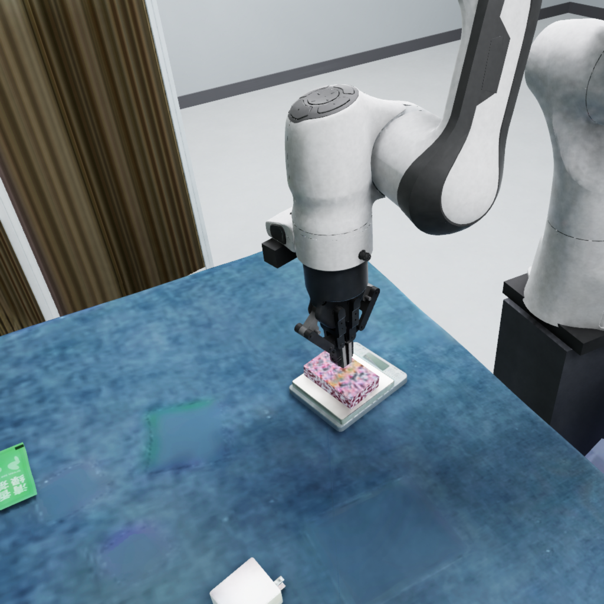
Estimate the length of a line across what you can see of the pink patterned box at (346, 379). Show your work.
Actual size: about 9.2 cm
Edge pixels: (315, 356), (367, 395)
Apparent size = sqrt((367 - 315)^2 + (395 - 356)^2) = 65 px
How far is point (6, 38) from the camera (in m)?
1.287
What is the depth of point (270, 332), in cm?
95.1
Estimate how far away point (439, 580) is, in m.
0.613
